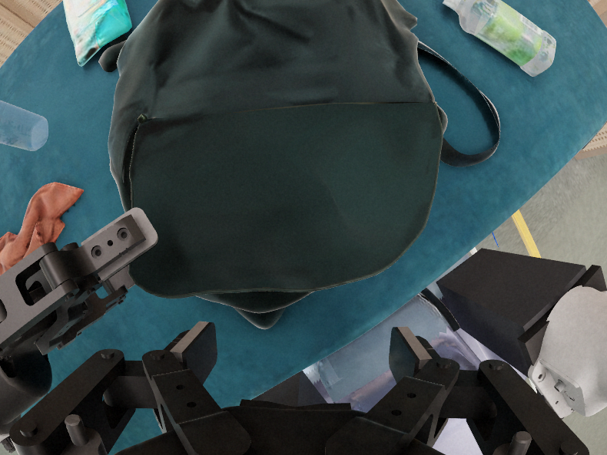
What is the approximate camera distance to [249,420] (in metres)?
0.07

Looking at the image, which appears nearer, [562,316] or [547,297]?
[562,316]

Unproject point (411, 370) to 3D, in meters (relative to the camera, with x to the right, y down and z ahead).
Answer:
(0.040, 0.054, 0.105)

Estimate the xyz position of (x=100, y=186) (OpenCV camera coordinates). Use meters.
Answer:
(-0.258, -0.049, 0.342)

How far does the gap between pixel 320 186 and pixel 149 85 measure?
0.20m

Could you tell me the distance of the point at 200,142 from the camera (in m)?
0.24

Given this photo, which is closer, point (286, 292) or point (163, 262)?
point (163, 262)

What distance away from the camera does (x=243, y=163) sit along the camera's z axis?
221 mm

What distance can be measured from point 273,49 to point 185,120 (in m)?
0.10

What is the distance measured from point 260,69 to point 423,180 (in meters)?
0.17

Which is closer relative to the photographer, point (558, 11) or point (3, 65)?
point (558, 11)

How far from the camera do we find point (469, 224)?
0.33m

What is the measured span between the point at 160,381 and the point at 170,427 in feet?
0.06

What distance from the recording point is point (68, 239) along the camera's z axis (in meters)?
0.35

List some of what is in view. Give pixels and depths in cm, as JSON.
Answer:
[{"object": "black backpack", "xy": [332, 162], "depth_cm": 21.8}]

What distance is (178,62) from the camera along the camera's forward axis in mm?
258

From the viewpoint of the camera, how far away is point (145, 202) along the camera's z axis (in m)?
0.21

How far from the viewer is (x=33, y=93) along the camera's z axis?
0.34 m
